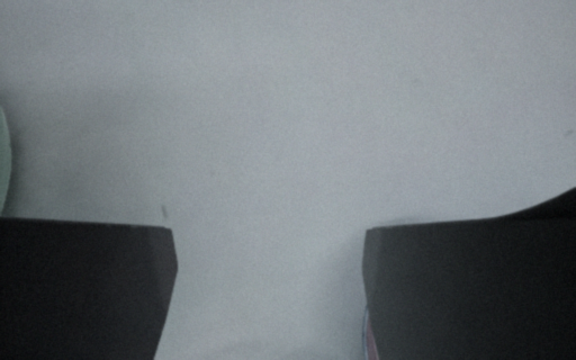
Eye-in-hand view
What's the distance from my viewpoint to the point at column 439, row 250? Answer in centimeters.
6.1 centimeters
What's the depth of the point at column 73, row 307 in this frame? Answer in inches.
2.5 inches
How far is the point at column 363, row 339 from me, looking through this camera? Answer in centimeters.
25.4 centimeters
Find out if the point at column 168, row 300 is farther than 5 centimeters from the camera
yes
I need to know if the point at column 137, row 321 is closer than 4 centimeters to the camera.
no
